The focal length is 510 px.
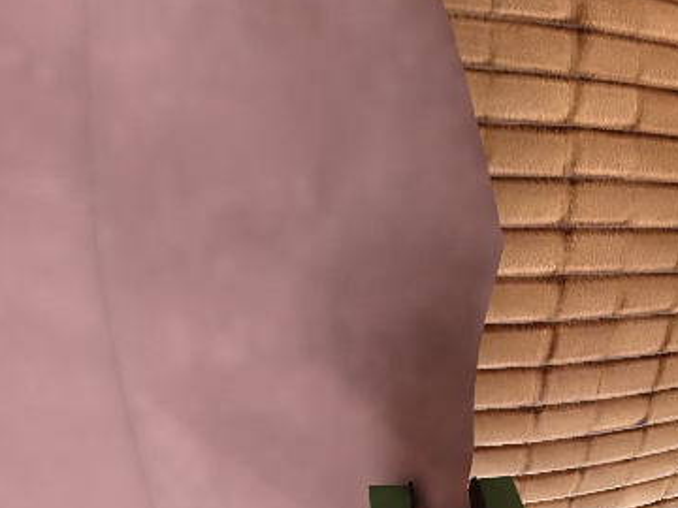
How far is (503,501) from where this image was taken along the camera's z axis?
8.4 centimetres

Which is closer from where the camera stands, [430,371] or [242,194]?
[430,371]

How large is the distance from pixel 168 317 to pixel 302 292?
0.06 m

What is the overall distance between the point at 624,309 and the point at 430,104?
0.18 meters

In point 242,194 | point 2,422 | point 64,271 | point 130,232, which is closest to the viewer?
point 242,194

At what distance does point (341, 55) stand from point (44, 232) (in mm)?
151

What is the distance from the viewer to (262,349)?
0.13 m

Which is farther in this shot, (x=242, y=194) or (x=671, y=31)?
(x=671, y=31)

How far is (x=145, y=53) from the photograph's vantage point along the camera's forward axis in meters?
0.14

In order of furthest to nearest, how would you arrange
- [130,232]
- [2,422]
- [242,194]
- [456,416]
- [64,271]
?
1. [2,422]
2. [64,271]
3. [130,232]
4. [242,194]
5. [456,416]

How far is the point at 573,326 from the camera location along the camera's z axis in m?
0.22

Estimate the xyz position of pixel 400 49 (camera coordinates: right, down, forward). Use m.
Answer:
(0.011, -0.038, 0.089)

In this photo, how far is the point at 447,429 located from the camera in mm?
91

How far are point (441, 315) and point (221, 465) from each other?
0.10m

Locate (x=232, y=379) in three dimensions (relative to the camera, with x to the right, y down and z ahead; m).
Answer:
(-0.030, 0.036, 0.141)

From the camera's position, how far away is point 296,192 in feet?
0.37

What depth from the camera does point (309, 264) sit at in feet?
0.37

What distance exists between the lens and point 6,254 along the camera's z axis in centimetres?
18.9

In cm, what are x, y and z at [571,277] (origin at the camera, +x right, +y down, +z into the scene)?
(10.4, 1.2, 21.1)

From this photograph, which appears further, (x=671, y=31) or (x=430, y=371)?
(x=671, y=31)

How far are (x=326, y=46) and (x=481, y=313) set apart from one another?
62 millimetres

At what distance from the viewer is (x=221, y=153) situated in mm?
127

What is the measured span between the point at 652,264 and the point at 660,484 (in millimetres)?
147
